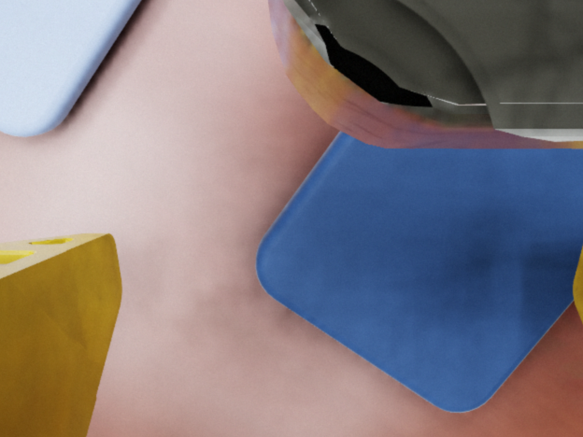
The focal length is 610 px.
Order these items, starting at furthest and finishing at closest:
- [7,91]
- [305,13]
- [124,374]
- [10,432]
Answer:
[124,374] → [7,91] → [10,432] → [305,13]

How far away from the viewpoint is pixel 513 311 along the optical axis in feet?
0.505

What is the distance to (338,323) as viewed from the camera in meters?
0.153

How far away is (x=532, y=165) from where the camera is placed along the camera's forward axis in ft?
0.479

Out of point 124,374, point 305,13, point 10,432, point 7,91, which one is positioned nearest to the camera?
point 305,13

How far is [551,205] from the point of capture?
0.148 metres

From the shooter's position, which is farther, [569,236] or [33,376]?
[569,236]

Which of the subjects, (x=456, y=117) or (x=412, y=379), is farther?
(x=412, y=379)

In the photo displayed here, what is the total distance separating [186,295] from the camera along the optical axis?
0.530ft

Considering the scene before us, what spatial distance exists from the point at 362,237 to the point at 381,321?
22 millimetres

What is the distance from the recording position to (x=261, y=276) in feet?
0.494

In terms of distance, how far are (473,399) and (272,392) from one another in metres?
0.053

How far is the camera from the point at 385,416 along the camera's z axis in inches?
6.74

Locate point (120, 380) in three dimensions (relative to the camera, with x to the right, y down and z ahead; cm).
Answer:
(-4.6, 4.4, 16.6)

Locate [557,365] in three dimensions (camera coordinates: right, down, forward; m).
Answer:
(0.073, 0.041, 0.169)

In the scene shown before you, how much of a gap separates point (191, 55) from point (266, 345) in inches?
3.06

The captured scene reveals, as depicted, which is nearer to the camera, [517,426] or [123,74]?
[123,74]

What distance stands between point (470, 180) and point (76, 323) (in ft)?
0.311

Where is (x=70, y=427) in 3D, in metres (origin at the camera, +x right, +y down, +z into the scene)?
(-0.034, 0.032, 0.095)

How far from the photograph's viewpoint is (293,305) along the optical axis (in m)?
0.152

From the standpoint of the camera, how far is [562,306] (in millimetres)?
154

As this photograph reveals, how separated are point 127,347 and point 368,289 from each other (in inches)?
2.61

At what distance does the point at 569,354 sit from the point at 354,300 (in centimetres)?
6.5
